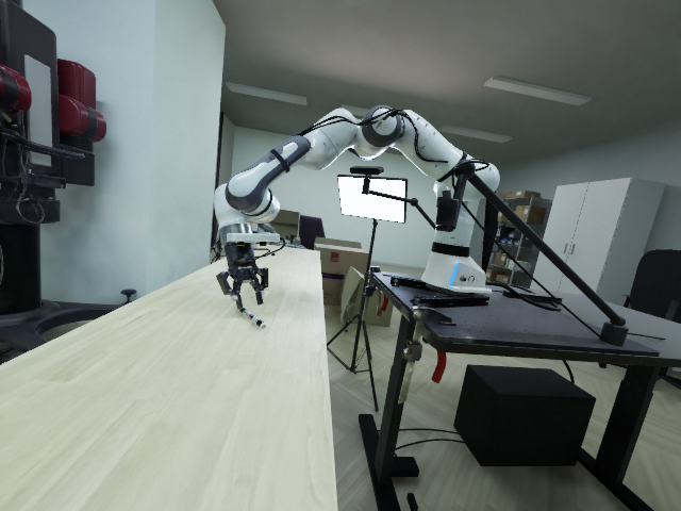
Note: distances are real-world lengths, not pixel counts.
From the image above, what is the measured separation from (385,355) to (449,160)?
5.250 feet

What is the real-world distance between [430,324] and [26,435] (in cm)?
66.4

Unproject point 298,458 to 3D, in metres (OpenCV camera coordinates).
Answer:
(-0.052, 0.249, 0.309)

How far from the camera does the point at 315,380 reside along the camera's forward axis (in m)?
0.46

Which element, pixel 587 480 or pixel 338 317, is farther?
pixel 338 317

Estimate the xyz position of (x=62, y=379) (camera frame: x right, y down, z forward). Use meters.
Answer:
(-0.416, 0.185, 0.377)

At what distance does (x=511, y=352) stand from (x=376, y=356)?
4.750 feet

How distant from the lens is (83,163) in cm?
142.9

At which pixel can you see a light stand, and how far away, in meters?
[351,369], 1.579 meters

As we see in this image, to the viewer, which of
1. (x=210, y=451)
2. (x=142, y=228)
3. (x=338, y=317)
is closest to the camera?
(x=210, y=451)

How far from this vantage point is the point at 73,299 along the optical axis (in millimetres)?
1749

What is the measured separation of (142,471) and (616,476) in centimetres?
173.8

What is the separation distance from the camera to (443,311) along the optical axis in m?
0.72

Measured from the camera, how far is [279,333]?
60.9 centimetres

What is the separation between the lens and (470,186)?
707 mm

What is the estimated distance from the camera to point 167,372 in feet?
1.39

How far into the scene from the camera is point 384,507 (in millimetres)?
869

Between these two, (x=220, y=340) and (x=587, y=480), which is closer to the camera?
(x=220, y=340)
